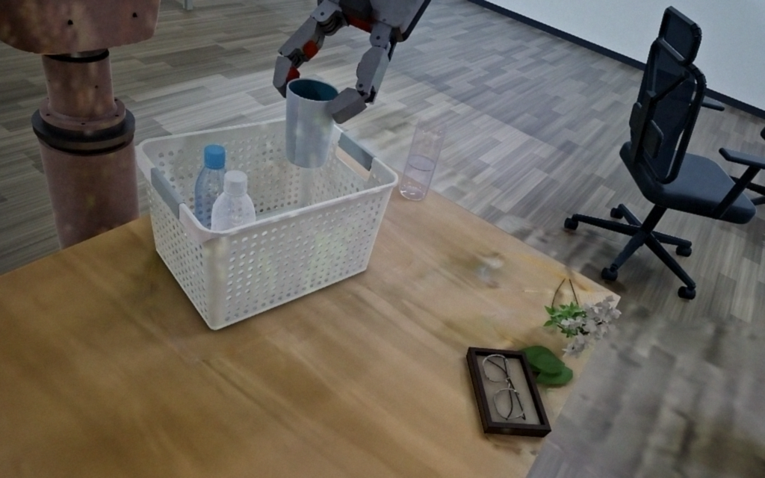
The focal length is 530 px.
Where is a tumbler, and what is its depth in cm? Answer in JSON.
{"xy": [308, 95], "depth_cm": 82.3}
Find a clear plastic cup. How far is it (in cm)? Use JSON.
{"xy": [427, 146], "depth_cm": 114.8}
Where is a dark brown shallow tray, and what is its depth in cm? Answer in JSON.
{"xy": [529, 387], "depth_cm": 85.6}
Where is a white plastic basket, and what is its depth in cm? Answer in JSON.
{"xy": [283, 255], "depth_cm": 81.5}
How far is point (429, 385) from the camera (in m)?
0.835
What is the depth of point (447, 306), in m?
0.984
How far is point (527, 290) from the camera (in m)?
1.070
